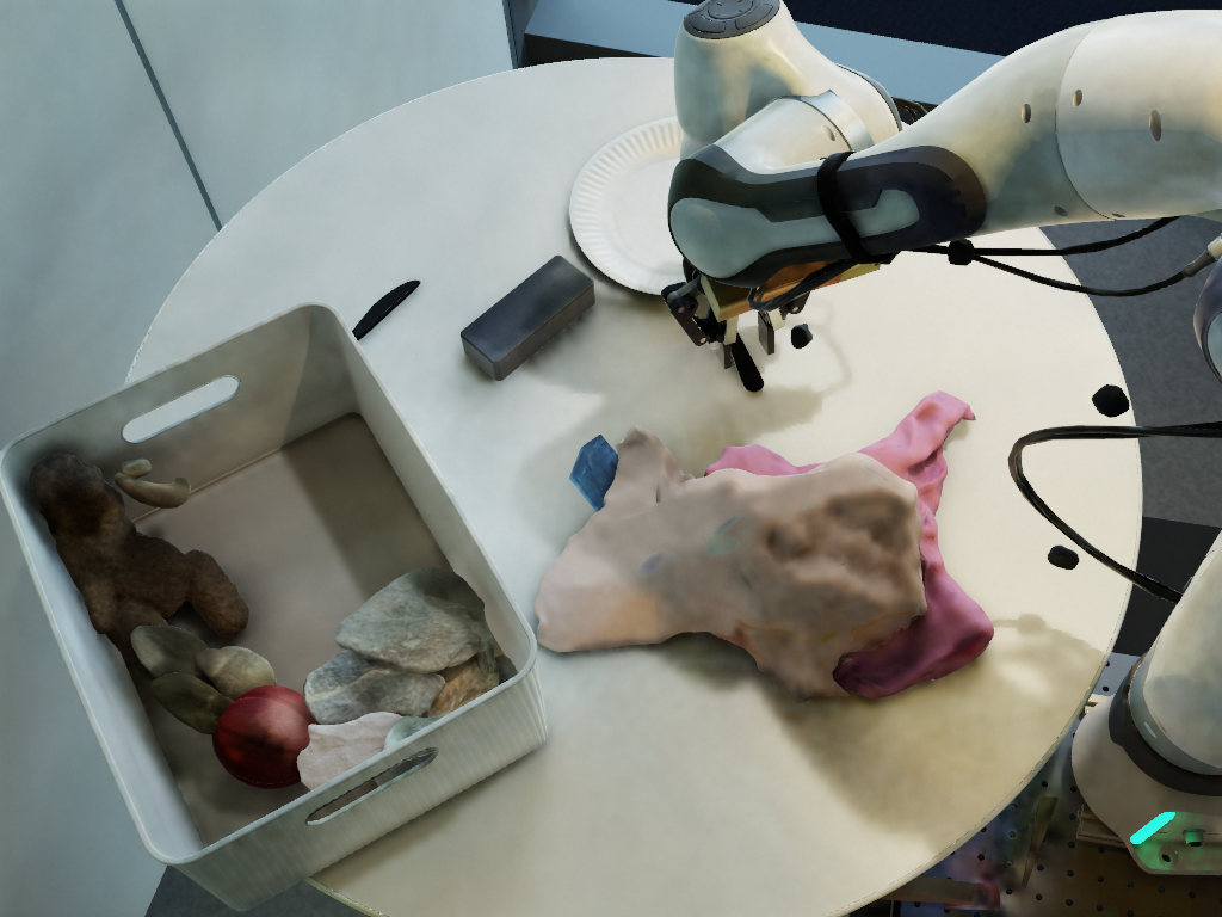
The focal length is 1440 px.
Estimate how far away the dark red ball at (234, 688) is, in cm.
109.4
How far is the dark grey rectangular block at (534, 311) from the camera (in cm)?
134.7
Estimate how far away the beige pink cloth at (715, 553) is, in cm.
117.2
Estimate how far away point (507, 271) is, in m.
1.374
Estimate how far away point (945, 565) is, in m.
1.191
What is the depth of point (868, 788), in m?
1.100
